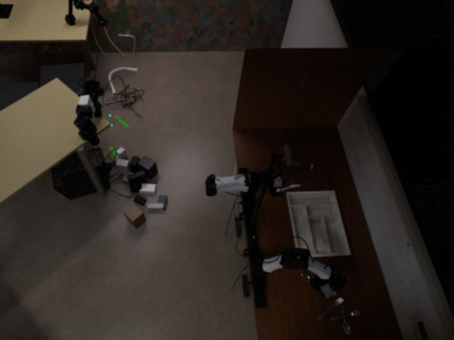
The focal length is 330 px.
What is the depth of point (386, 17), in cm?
193.3
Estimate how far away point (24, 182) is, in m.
2.14
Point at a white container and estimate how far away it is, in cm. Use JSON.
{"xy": [320, 226], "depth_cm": 211.0}
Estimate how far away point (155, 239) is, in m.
2.76
